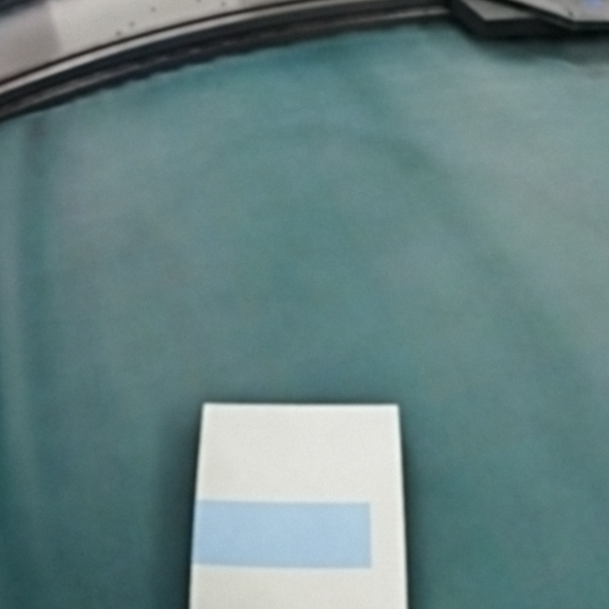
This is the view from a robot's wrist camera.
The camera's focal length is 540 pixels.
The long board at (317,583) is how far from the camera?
About 11.7 centimeters.
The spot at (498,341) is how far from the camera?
About 16.9 centimeters.
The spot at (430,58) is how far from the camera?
About 25.8 centimeters.
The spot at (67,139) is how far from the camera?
About 23.0 centimeters.
